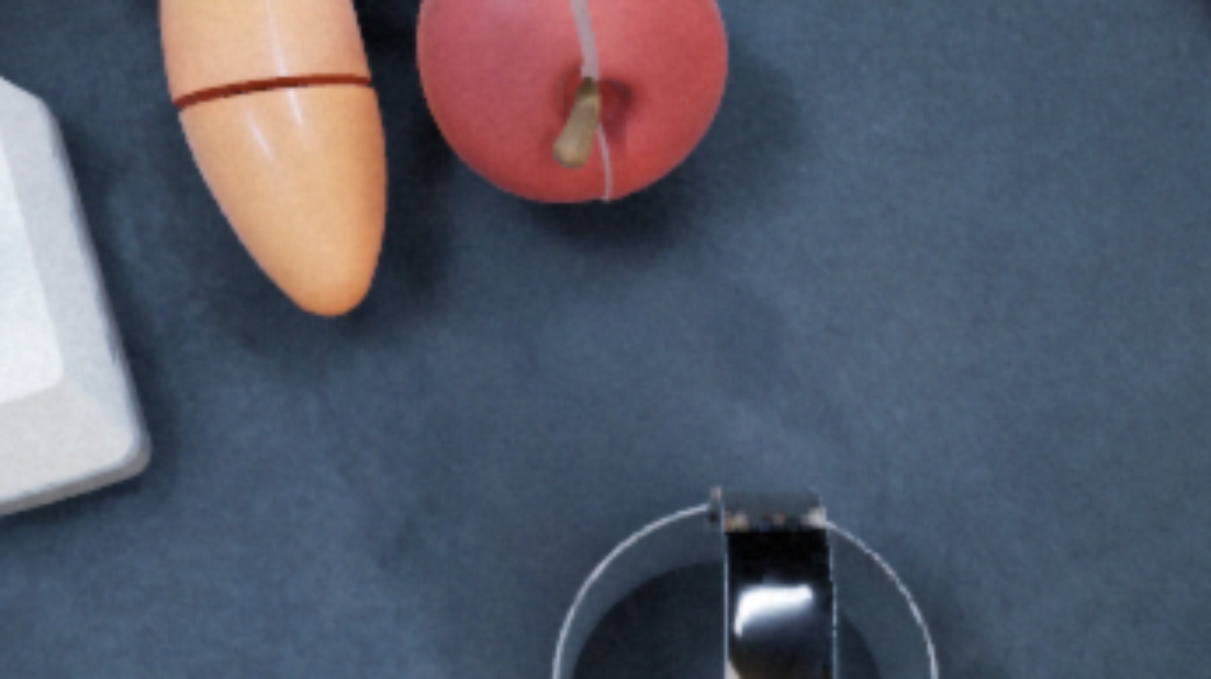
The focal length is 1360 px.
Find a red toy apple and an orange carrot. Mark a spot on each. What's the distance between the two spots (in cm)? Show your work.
Red toy apple: pixel (600, 64), depth: about 21.5 cm
Orange carrot: pixel (302, 106), depth: about 22.6 cm
Difference in the image plane: about 4.9 cm
Depth difference = 22.6 - 21.5 = 1.1 cm
Distance = sqrt(difference in the image plane^2 + depth difference^2) = sqrt(4.9^2 + 1.1^2) = 5.0 cm
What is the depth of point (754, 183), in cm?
25.6
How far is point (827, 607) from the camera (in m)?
0.158
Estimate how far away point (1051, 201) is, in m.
0.253
